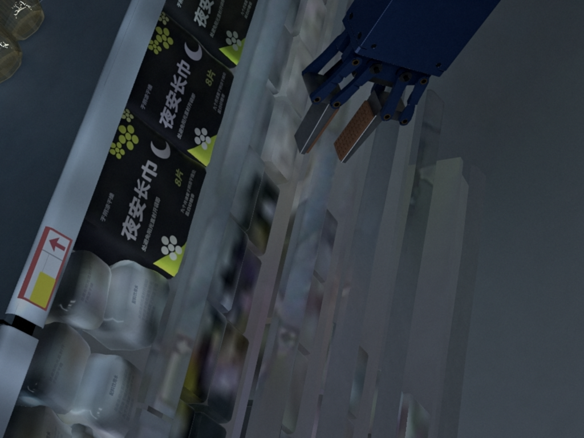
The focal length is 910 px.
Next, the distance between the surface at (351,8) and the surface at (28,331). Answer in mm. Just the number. 630
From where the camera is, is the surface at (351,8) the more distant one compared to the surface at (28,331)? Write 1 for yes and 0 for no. 0
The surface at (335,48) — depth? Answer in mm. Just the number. 703
